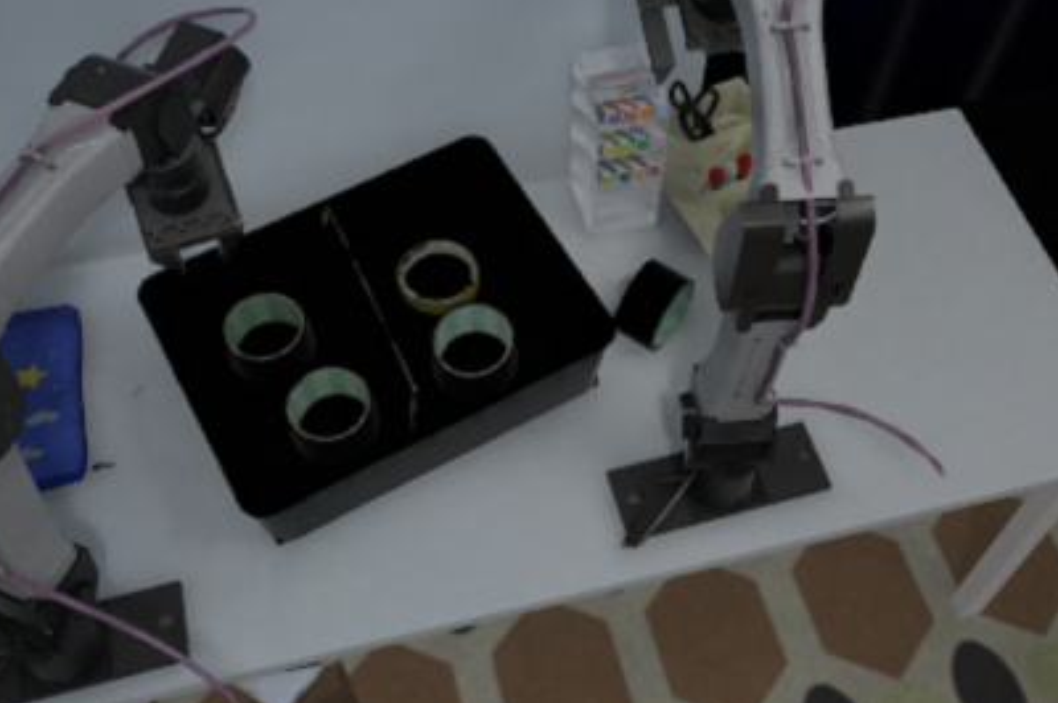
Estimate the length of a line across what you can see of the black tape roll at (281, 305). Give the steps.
Physical size ≈ 8.3 cm
Opposite edges: (230, 357), (306, 319)
Size in the image = sqrt((306 - 230)^2 + (357 - 319)^2) = 85 px
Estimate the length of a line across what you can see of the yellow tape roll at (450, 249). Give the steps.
Physical size ≈ 8.5 cm
Opposite edges: (402, 291), (474, 259)
Size in the image = sqrt((474 - 402)^2 + (291 - 259)^2) = 79 px
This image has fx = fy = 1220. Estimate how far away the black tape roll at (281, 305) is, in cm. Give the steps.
Depth = focal length * physical size / size in the image = 1220 * 8.3 / 85 = 119.1 cm
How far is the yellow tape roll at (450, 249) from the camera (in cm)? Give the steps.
Depth = focal length * physical size / size in the image = 1220 * 8.5 / 79 = 131.3 cm
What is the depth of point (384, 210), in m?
1.333
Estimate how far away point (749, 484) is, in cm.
116.7
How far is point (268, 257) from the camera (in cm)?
129.1
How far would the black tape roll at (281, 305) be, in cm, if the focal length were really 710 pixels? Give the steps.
Depth = focal length * physical size / size in the image = 710 * 8.3 / 85 = 69.3 cm
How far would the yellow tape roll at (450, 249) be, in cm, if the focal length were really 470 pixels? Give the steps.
Depth = focal length * physical size / size in the image = 470 * 8.5 / 79 = 50.6 cm
